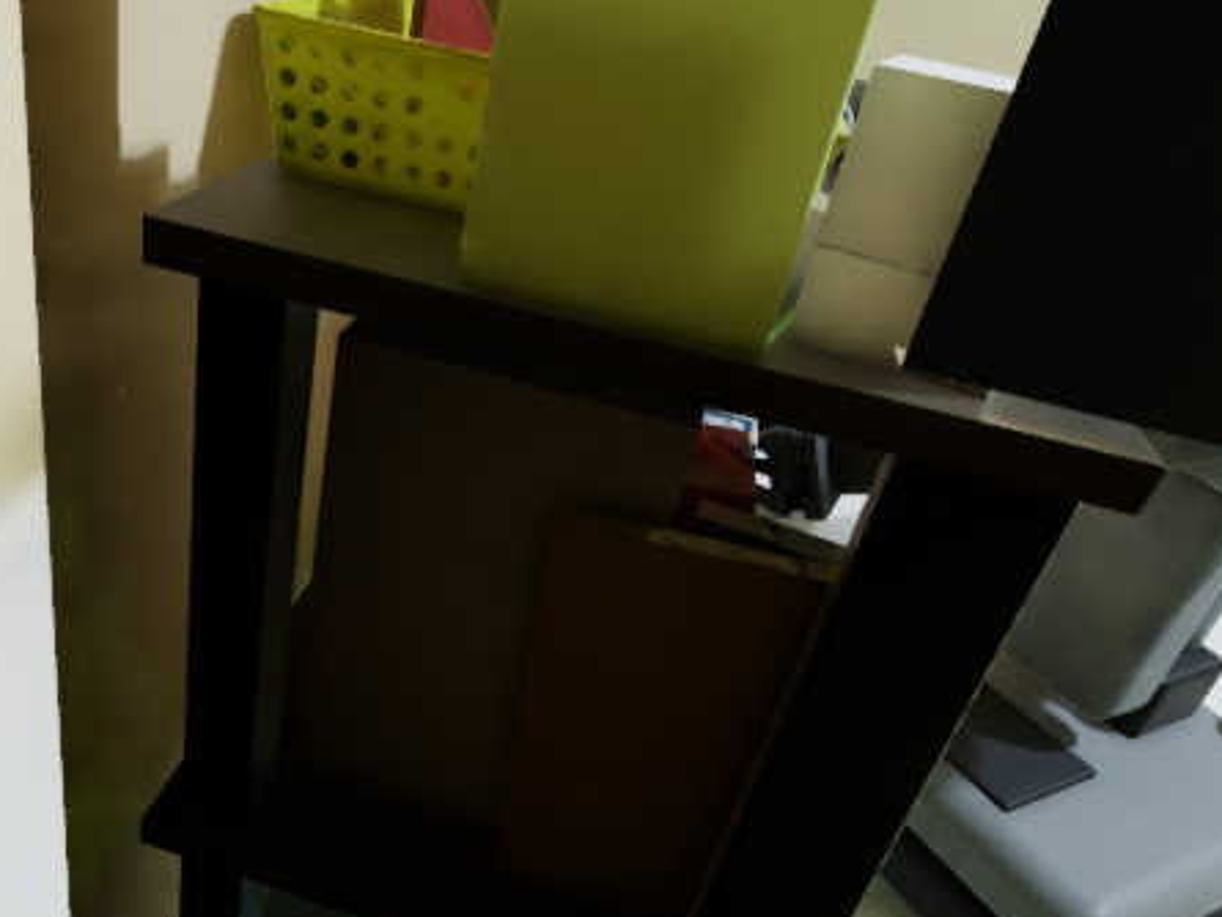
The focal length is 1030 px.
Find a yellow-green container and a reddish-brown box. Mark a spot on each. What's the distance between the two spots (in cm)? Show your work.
Yellow-green container: at (611, 177), depth ≈ 36.3 cm
Reddish-brown box: at (649, 649), depth ≈ 49.3 cm
Offset in the image plane ≈ 19.2 cm
Depth offset = 49.3 - 36.3 = 13.0 cm
Total distance = sqrt(offset in the image plane^2 + depth offset^2) = sqrt(19.2^2 + 13.0^2) = 23.2 cm
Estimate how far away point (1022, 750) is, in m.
1.07
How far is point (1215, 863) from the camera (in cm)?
99.5
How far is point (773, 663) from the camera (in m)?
0.48
